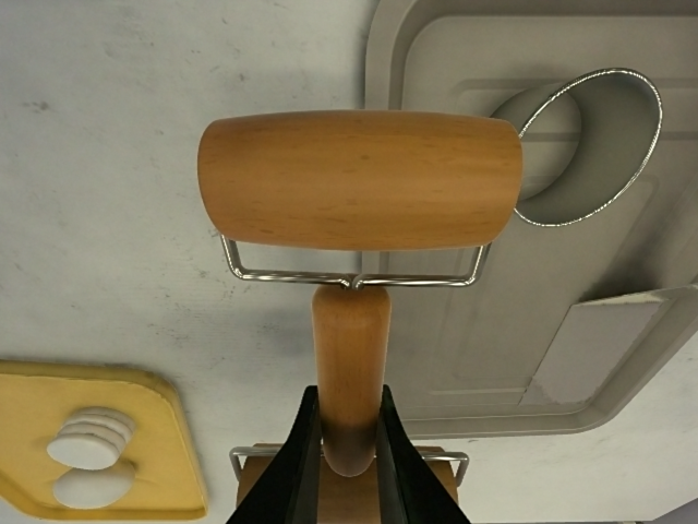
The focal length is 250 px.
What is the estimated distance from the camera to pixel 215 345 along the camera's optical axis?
0.199 meters

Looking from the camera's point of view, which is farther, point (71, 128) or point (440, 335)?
point (440, 335)

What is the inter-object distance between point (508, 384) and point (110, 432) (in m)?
0.366

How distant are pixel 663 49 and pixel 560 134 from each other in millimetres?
49

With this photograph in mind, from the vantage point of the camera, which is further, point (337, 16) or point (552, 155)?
point (552, 155)

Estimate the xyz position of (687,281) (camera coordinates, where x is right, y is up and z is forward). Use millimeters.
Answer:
(248, -14, 181)

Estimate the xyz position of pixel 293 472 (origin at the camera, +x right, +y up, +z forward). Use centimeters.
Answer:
(-1.6, -5.9, 7.0)

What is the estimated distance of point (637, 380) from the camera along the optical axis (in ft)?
0.725

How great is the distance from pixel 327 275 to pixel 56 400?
31.9cm

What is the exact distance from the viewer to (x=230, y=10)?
0.337 ft

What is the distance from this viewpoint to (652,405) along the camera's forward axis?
0.265 m

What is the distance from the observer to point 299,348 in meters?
0.204

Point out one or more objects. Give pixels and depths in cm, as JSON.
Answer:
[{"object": "metal spatula", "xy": [568, 371], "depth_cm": 22.6}, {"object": "silver round cutter ring", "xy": [621, 116], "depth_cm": 10.7}, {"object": "wooden double-ended rolling pin", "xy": [446, 187], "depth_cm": 4.4}, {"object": "white dumpling wrapper", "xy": [95, 430], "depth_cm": 21.5}]

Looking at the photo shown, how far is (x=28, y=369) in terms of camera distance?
0.192m

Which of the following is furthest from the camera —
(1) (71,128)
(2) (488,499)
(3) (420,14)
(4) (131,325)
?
(2) (488,499)

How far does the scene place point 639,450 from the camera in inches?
12.49

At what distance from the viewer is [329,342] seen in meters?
0.069

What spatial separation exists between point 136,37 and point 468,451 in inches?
17.69
